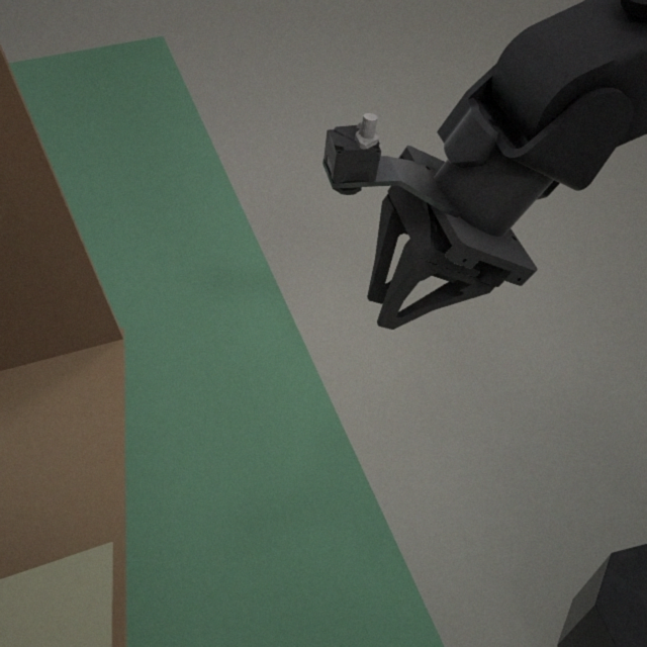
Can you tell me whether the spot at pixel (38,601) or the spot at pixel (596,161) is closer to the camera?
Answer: The spot at pixel (596,161).
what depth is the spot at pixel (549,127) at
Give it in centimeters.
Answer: Around 31.4cm.
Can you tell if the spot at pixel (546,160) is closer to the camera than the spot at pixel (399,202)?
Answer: Yep.
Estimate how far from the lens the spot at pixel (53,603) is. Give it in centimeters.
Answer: Around 41.0cm.
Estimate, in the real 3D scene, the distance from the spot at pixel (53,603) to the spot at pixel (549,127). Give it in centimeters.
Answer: Around 41.9cm.
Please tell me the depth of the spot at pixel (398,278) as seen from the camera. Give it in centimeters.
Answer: Around 39.0cm.
